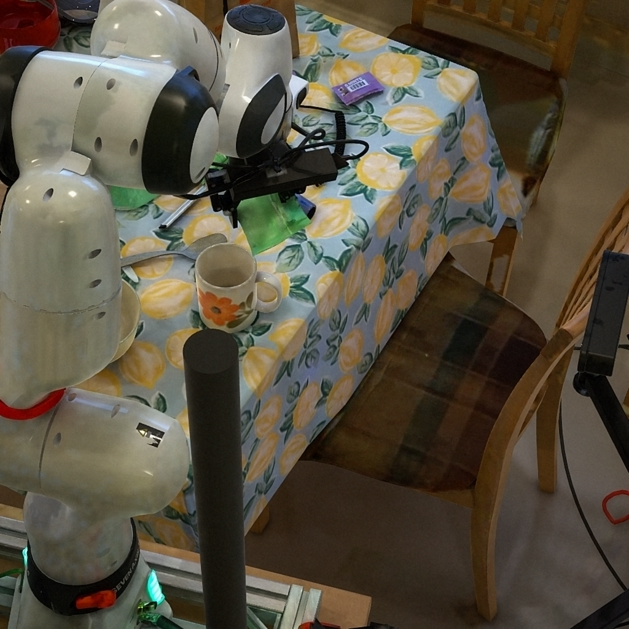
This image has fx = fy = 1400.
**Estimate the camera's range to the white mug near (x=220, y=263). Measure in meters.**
1.96 metres

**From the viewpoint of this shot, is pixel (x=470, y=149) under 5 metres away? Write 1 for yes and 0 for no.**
1

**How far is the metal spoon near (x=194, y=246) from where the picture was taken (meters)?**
2.05 metres

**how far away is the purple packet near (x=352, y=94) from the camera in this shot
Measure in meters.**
2.23 metres

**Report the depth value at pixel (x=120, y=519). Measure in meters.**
1.38 metres

